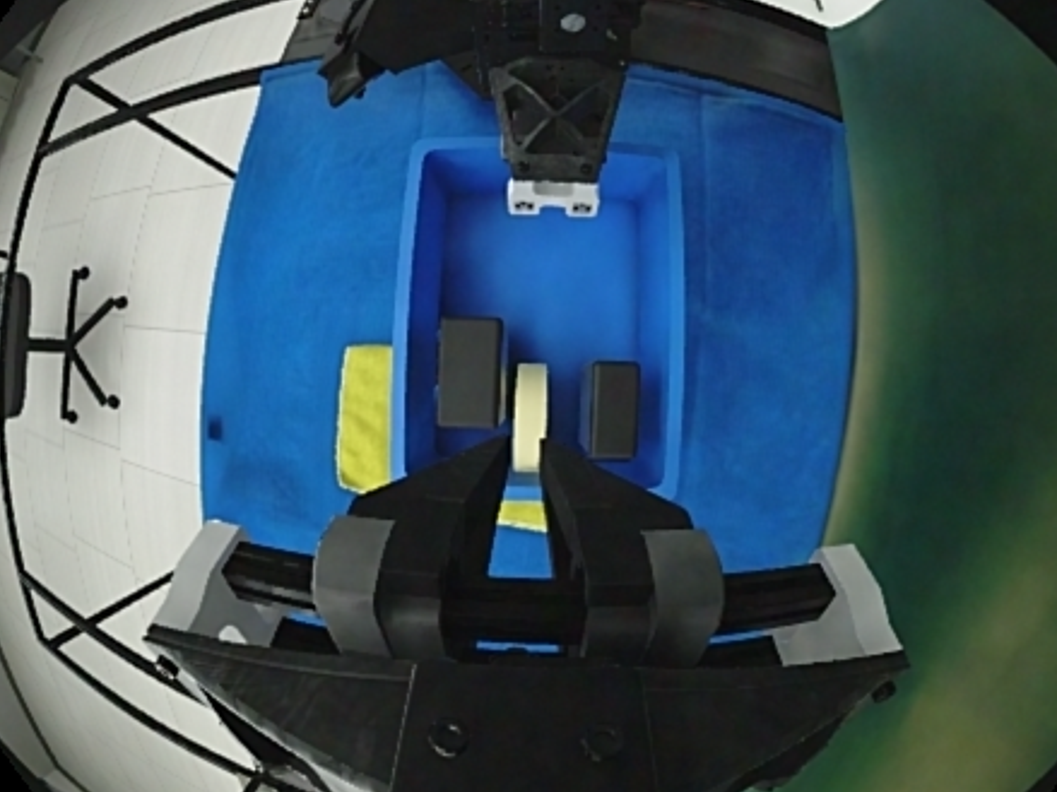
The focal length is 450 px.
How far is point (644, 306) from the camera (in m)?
0.324
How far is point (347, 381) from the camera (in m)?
0.403
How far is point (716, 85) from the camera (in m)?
0.379
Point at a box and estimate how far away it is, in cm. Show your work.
Position in the image: (461, 340)
Edge pixels: (469, 428), (474, 315)
Apparent span = sqrt((474 - 469)**2 + (428 - 315)**2) = 113 px
Physical span ~ 6.9 cm
Distance from the camera = focal length * physical span / apparent span = 450 * 6.9 / 113 = 27.5 cm
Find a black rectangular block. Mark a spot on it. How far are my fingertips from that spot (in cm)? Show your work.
Where the fingertips would meet: pixel (524, 446), depth ~ 15.8 cm
Black rectangular block: pixel (619, 398), depth ~ 26.5 cm
Ahead = object depth - fingertip depth = 26.5 - 15.8 = 10.7 cm
Right of the fingertips ~ 5.3 cm
Down from the fingertips ~ -1.4 cm
Total distance = sqrt(ahead**2 + right**2 + down**2) = sqrt(10.7**2 + 5.3**2 + (-1.4)**2) = 12.0 cm
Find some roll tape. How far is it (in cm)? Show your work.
Position in the image: (533, 396)
Edge pixels: (530, 364), (530, 471)
Apparent span = 471 - 364 = 107 px
Physical span ~ 6.7 cm
Distance from the camera = focal length * physical span / apparent span = 450 * 6.7 / 107 = 28.2 cm
